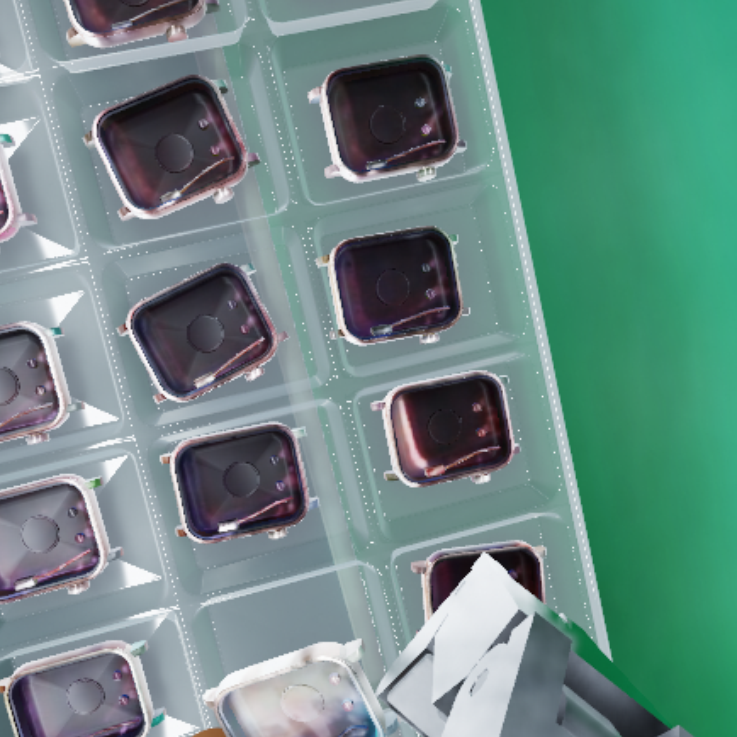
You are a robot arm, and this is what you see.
> I'm trying to tell which is farther from the camera, the watch case at 309,729 or the surface at 238,333.
The farther one is the surface at 238,333.
> Looking at this photo, is the surface at 21,722 or the surface at 554,695 farther from where the picture was taken?
The surface at 21,722 sits farther back.
> So how far away from us is the surface at 247,359 in this picture?
7.9 inches, roughly.
> Find how much deeper the surface at 428,588 is than the surface at 337,686 in this image.
By about 1.6 inches.
> Range to the surface at 382,269?
Around 8.2 inches.
